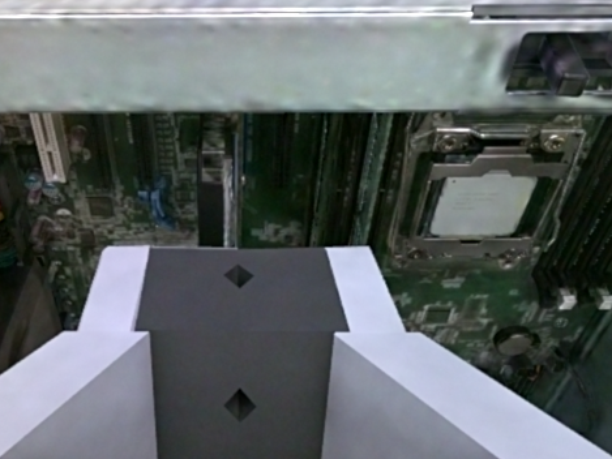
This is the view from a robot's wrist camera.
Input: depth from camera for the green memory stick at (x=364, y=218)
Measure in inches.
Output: 11.3
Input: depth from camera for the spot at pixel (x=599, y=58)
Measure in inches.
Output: 4.2
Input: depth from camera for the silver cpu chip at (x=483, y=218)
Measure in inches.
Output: 12.6
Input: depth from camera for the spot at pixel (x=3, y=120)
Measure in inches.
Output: 10.4
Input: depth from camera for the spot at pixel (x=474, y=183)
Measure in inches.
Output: 11.9
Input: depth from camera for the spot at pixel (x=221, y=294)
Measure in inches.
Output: 2.4
